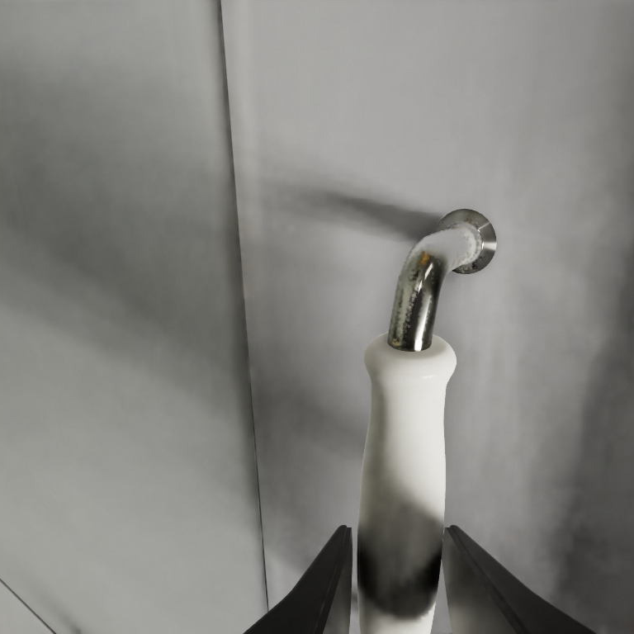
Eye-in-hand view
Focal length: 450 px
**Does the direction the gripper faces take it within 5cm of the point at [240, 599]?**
nope

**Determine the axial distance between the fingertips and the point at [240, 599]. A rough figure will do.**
roughly 4cm

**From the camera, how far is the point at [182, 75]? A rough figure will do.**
roughly 13cm

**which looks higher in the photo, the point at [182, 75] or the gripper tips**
the point at [182, 75]

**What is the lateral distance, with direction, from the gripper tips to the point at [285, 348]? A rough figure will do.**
left by 3cm

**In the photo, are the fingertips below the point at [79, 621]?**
nope

